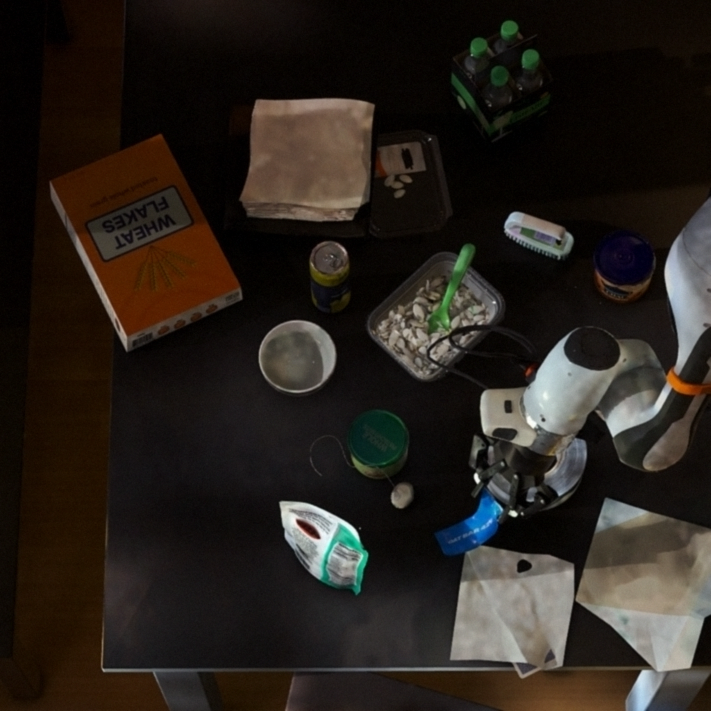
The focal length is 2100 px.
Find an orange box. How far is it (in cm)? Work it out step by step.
Location: (123, 228)
Edge pixels: (104, 157), (186, 324)
Size in pixels = √((186 − 104)² + (324 − 157)²) = 186 px
Physical size ≈ 29.4 cm
Distance from the camera = focal length × physical size ÷ size in pixels = 2100 × 29.4 ÷ 186 = 331.9 cm
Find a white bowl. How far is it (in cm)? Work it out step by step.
Location: (288, 350)
Edge pixels: (259, 357), (336, 357)
Size in pixels = 336 − 259 = 77 px
Physical size ≈ 11.4 cm
Distance from the camera = focal length × physical size ÷ size in pixels = 2100 × 11.4 ÷ 77 = 310.9 cm
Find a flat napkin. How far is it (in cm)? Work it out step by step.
Location: (534, 603)
Edge pixels: (458, 601), (570, 617)
Size in pixels = √((570 − 458)² + (617 − 601)²) = 113 px
Physical size ≈ 16.1 cm
Distance from the camera = focal length × physical size ÷ size in pixels = 2100 × 16.1 ÷ 113 = 299.2 cm
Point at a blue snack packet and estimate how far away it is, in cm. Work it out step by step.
Location: (487, 514)
Edge pixels: (443, 552), (497, 502)
Size in pixels = √((497 − 443)² + (552 − 502)²) = 74 px
Physical size ≈ 10.2 cm
Distance from the camera = focal length × physical size ÷ size in pixels = 2100 × 10.2 ÷ 74 = 289.5 cm
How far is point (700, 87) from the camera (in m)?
3.30
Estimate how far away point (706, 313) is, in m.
2.54
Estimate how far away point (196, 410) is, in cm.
310.7
